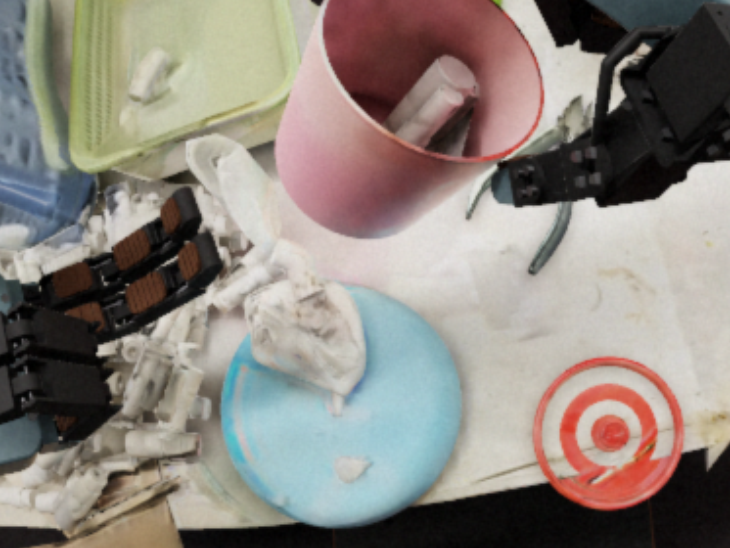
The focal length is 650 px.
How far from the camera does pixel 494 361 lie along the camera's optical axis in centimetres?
47.9

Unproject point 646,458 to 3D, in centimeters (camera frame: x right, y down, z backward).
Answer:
(20.7, 13.9, -43.5)

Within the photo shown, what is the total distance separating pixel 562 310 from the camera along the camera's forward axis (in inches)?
18.92

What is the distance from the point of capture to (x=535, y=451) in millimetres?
450

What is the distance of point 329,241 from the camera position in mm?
532

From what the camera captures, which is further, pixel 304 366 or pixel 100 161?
pixel 100 161

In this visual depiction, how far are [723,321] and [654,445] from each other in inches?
4.48

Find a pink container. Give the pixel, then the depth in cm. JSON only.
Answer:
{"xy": [343, 153], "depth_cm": 24.3}

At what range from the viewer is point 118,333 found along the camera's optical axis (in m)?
0.351

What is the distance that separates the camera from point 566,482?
0.444 meters

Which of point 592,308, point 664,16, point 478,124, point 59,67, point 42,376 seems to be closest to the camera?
point 664,16

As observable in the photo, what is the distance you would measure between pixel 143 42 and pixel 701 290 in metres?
0.594

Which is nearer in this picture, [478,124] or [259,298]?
[478,124]

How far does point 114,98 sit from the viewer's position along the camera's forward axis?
0.576m

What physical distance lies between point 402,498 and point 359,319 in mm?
132

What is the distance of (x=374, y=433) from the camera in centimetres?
45.4

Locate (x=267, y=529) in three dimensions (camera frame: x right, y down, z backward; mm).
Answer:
(-202, 494, -1193)

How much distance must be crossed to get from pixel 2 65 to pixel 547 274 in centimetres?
54.8

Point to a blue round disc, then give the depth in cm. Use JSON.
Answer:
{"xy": [413, 363], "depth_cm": 46.5}
